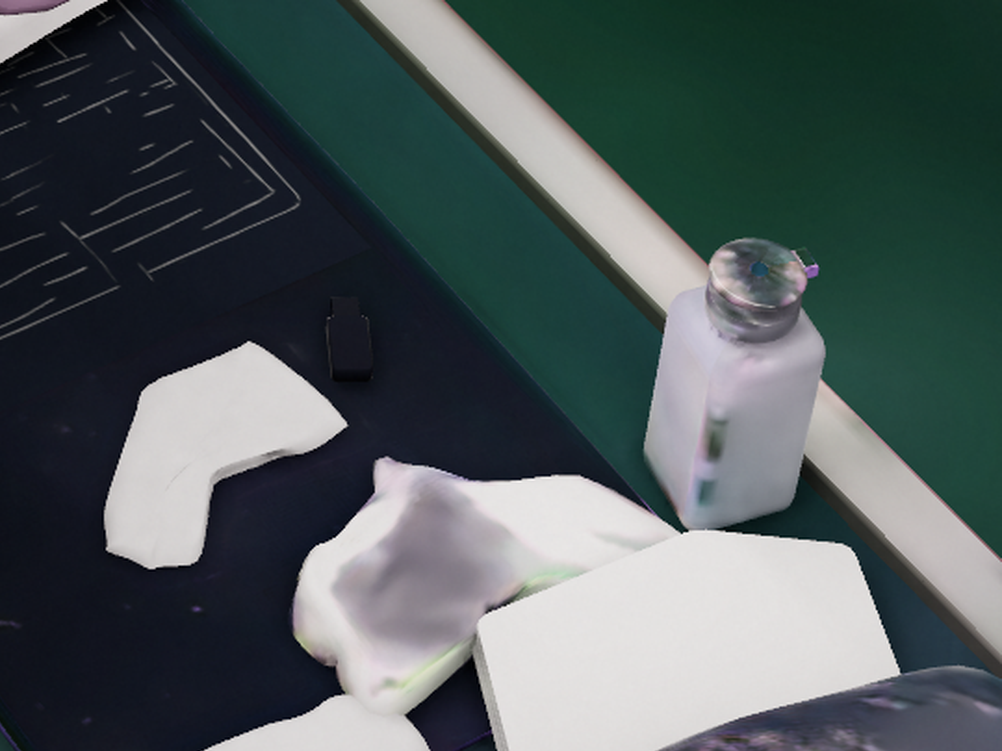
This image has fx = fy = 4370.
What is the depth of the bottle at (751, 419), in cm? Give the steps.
True size: about 6.7 cm
Opposite edges: (653, 398), (808, 432)
Size in the image = sqrt((808 - 653)^2 + (432 - 398)^2) = 159 px
Distance from the camera = focal length * true size / size in the image = 4370 * 6.7 / 159 = 184.1 cm
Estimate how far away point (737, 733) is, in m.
1.67
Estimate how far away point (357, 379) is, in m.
1.89
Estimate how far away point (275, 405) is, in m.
1.87
